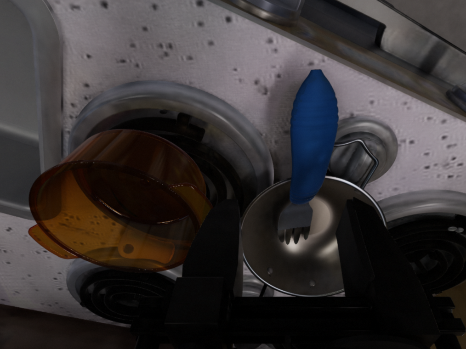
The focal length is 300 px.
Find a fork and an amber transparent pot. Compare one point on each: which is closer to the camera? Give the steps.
Fork: pixel (320, 110), depth ≈ 13.8 cm
Amber transparent pot: pixel (134, 202), depth ≈ 19.7 cm
Depths: 13.8 < 19.7
Closer to the camera: fork
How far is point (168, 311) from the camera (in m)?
0.082
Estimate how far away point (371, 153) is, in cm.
16.8
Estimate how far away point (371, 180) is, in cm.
20.2
